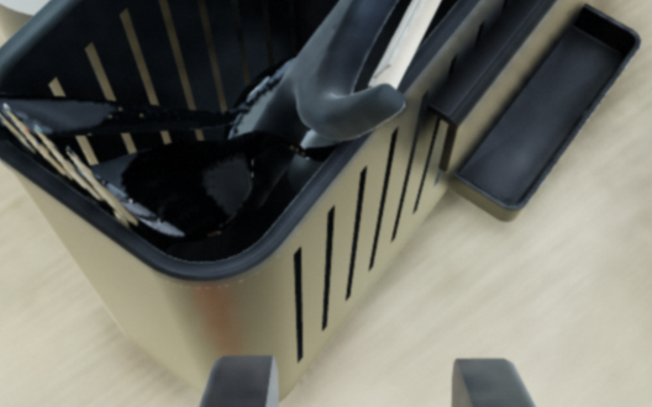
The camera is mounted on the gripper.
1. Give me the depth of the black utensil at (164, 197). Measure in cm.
17.1 centimetres
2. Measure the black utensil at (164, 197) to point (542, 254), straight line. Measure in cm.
13.5 centimetres
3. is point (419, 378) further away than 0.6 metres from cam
nope
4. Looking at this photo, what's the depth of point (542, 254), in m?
0.269 metres
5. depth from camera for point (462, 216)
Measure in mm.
274 millimetres
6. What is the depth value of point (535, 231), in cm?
27.2 centimetres
